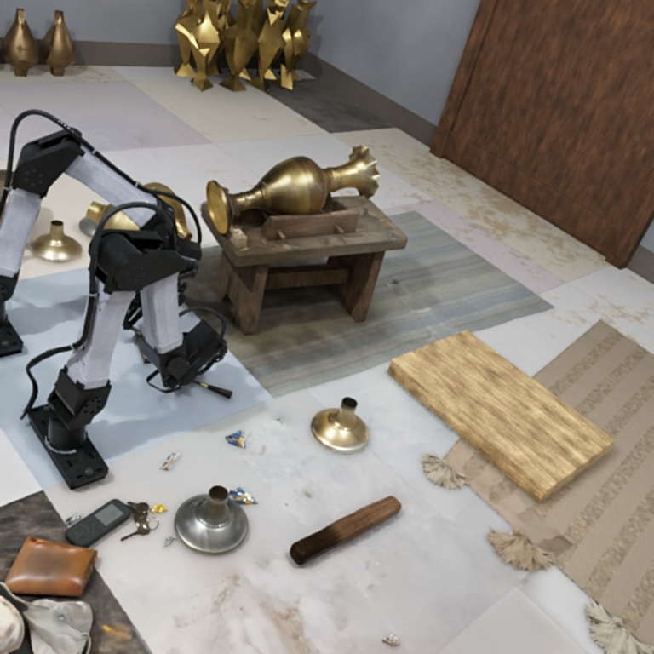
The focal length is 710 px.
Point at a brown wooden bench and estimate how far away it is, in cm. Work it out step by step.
Location: (241, 270)
Endpoints: (218, 270), (383, 256)
Size in pixels = sqrt((383 - 218)^2 + (270 - 256)^2) = 166 px
Actual size: about 41.3 cm
Depth = focal length * actual size / size in pixels = 710 * 41.3 / 166 = 176.6 cm
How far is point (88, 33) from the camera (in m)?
2.880
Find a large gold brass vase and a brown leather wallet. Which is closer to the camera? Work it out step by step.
Large gold brass vase: pixel (285, 192), depth: about 157.1 cm
Brown leather wallet: pixel (76, 567), depth: about 108.2 cm
Compare the depths: 108.2 < 157.1
Closer: brown leather wallet
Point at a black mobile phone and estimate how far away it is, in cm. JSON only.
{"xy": [99, 527], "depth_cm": 116.3}
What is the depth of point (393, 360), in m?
1.688
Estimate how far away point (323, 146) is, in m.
2.857
